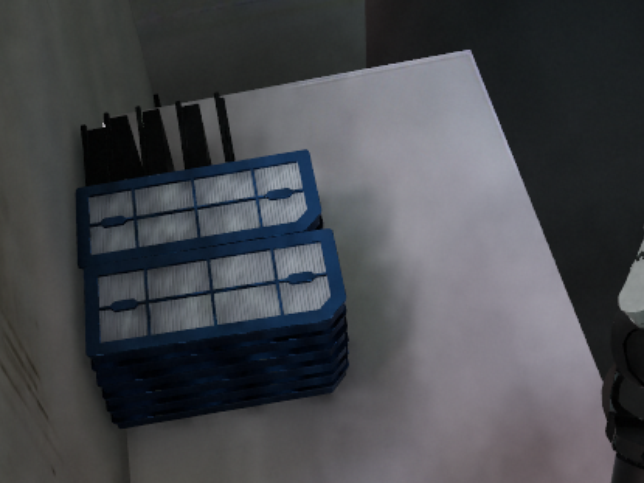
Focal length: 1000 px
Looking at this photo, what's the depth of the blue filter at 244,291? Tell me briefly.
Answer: Depth: 796 mm.
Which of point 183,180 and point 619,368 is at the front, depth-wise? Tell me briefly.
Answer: It's point 619,368.
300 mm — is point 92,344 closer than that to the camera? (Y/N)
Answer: N.
